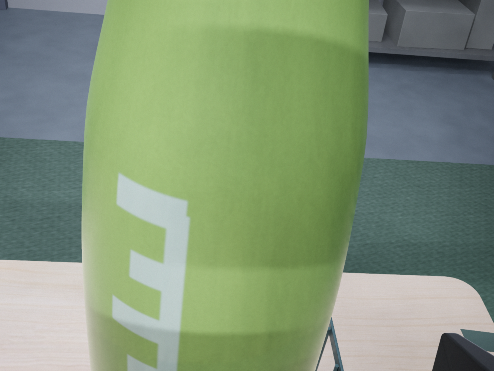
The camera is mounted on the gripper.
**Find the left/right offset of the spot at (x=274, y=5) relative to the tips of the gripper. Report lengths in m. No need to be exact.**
Right 0.01 metres.

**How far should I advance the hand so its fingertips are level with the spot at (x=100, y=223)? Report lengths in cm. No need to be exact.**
2 centimetres.

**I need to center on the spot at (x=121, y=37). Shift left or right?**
Left.

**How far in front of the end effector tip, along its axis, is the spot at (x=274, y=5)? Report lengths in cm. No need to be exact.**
1 centimetre.

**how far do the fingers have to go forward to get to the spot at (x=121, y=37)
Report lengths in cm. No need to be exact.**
2 centimetres.

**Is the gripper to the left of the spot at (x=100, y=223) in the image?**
Nope.

